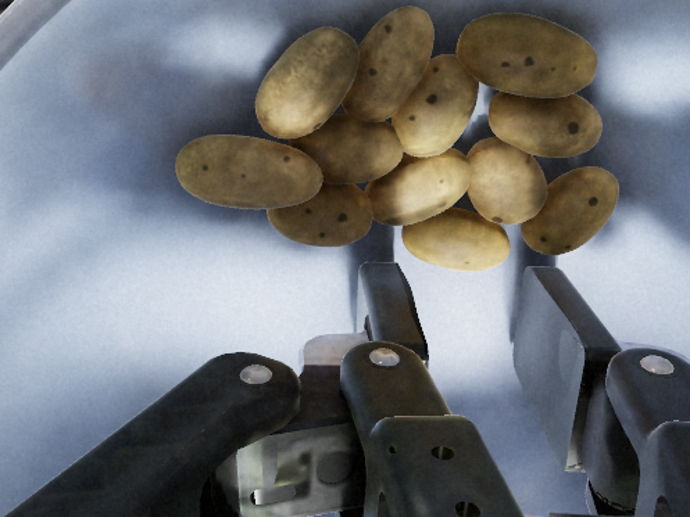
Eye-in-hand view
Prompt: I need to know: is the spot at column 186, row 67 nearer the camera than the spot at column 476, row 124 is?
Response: Yes

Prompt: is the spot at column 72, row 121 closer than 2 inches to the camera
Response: No

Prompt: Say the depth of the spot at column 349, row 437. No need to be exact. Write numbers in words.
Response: Five inches

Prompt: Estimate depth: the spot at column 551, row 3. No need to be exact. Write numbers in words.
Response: Six inches

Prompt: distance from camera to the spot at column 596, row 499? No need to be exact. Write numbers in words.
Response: Five inches

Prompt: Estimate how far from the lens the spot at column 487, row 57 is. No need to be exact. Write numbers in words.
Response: Five inches

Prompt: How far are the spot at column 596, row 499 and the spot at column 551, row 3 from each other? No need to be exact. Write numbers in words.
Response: Three inches

